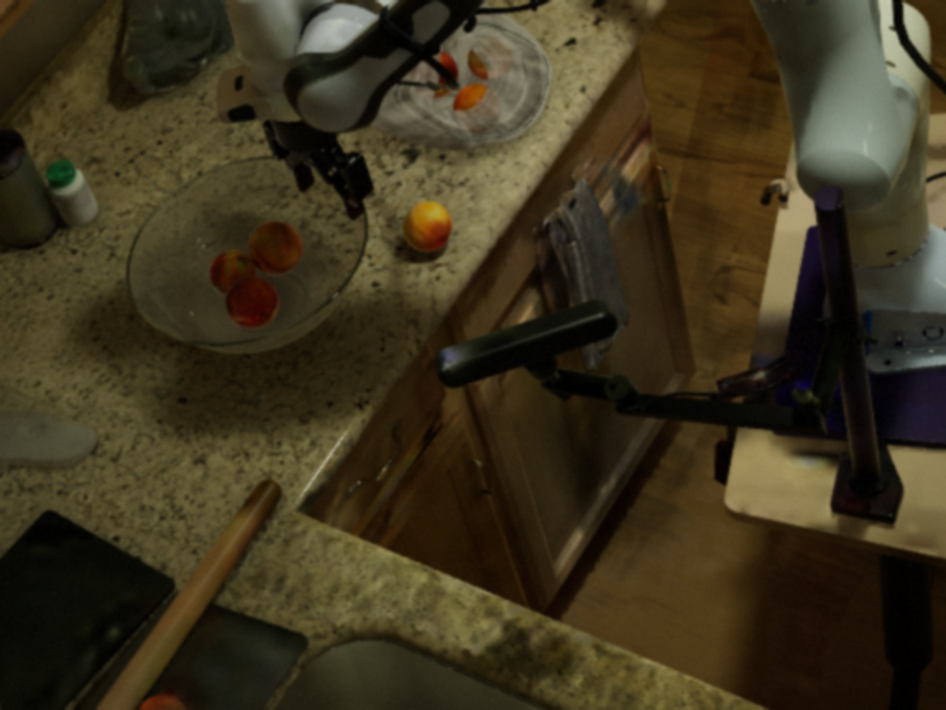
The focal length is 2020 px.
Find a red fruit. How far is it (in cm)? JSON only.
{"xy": [242, 303], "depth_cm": 239.3}
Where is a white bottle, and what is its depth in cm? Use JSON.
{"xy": [82, 202], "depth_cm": 261.2}
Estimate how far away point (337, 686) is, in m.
2.214
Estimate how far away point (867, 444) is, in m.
2.099
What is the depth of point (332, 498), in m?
2.405
